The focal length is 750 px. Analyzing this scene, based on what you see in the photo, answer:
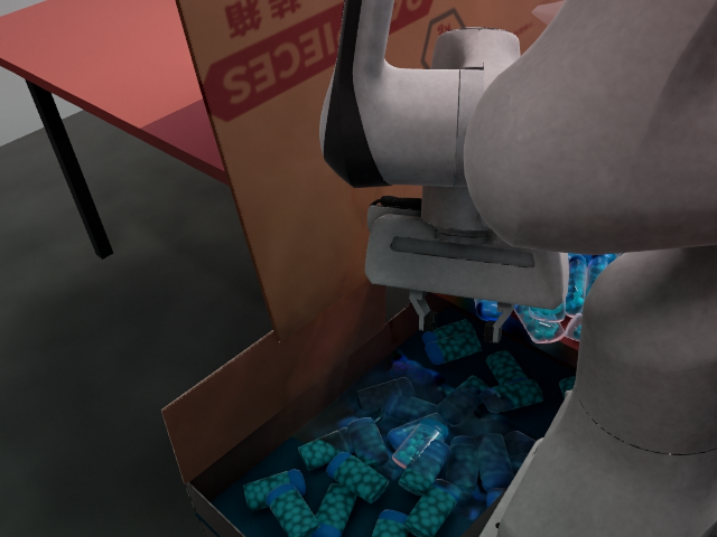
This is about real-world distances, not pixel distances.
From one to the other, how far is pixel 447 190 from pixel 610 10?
0.35 meters

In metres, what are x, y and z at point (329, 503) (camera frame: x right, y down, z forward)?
(-0.032, 0.262, 0.829)

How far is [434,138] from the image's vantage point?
58.1 cm

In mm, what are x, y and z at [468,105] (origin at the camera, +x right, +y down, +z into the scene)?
(85, -125, 576)

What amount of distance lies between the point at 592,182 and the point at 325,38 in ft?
1.44

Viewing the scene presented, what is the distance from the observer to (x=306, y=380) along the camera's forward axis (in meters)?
0.92

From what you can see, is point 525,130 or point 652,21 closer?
point 652,21

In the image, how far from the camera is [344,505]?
2.715 ft

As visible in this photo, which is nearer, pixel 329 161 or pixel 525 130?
pixel 525 130

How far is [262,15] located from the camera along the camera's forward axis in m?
0.67

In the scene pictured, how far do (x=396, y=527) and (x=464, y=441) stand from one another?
0.14 meters

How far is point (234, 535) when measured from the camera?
2.574ft

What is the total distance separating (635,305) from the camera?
451 millimetres

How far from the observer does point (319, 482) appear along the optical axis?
0.88 m

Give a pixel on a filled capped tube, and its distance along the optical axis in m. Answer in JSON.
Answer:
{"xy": [404, 458], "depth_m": 0.843}

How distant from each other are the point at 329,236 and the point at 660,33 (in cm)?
51.5

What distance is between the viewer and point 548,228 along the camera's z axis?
37.7 centimetres

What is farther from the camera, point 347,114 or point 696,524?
point 347,114
